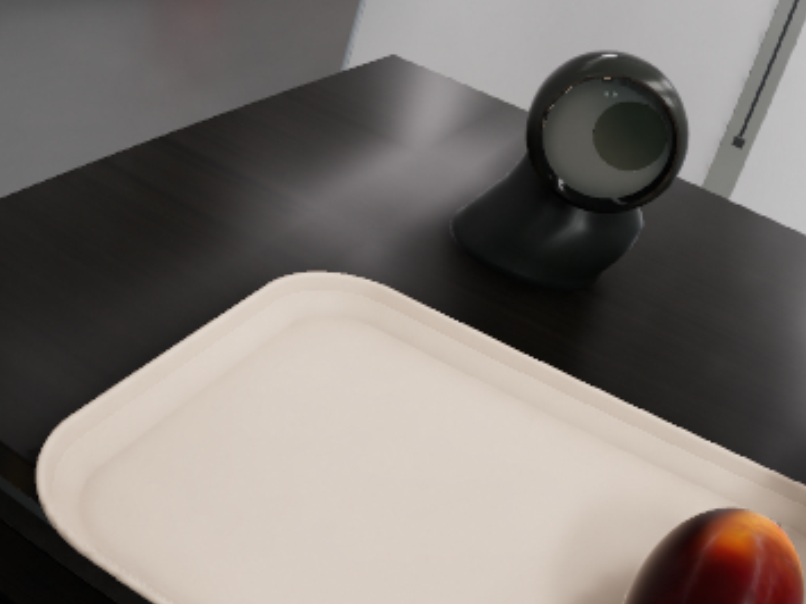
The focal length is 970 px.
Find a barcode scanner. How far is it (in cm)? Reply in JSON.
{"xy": [555, 219], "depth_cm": 59.7}
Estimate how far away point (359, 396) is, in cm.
44.9
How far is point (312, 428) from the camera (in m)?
0.42
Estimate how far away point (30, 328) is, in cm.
41.3
